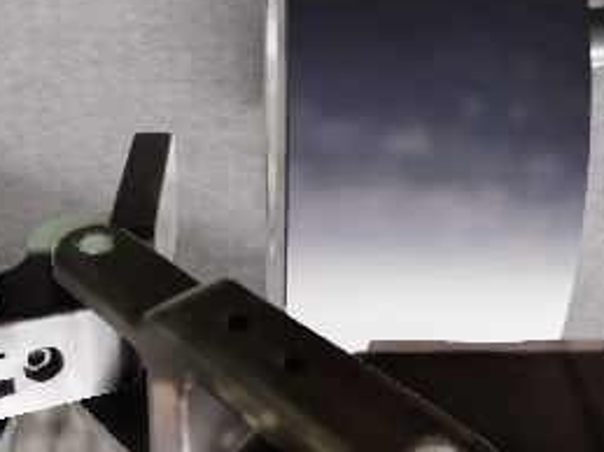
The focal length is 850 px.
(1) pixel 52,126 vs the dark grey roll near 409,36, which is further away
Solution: pixel 52,126
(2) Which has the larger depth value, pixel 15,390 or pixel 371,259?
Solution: pixel 371,259
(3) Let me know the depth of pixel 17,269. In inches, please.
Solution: 4.7 inches
